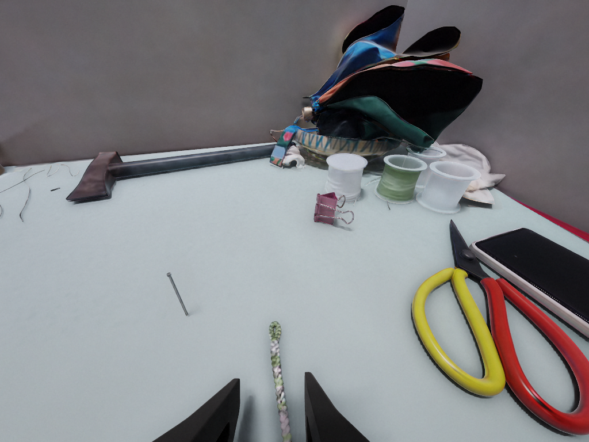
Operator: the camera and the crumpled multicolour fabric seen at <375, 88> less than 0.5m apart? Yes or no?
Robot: yes
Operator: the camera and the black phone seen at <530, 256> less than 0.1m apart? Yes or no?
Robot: no
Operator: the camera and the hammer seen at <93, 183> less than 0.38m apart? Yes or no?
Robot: yes
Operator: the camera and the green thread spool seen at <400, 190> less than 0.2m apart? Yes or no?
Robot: no
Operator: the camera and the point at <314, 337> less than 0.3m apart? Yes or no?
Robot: yes
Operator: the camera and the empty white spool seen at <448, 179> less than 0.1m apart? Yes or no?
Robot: no
